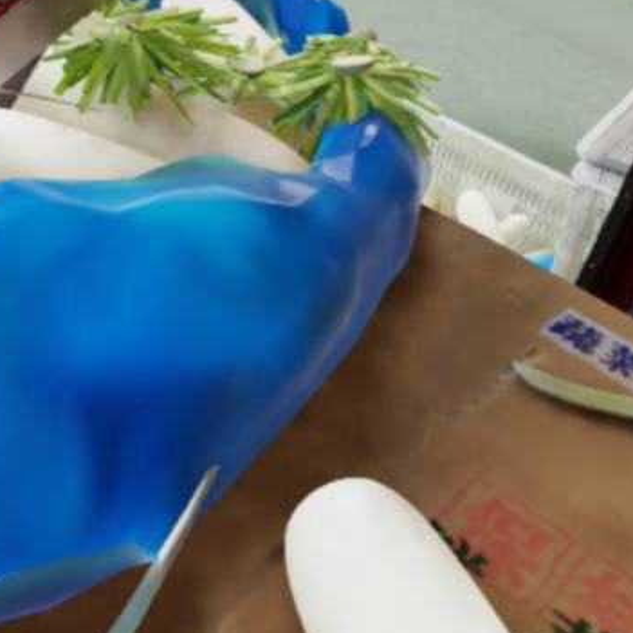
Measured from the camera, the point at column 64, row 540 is 26.7 centimetres away.
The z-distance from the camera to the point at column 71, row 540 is 26.8 centimetres.
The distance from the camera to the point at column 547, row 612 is 32.5 centimetres.
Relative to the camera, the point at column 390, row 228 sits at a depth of 42.0 centimetres.
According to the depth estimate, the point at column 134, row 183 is 32.0 centimetres from the camera.
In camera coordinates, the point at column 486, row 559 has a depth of 34.0 centimetres.
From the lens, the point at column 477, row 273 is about 49.3 centimetres away.
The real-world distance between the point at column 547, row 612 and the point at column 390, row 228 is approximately 19.8 centimetres.
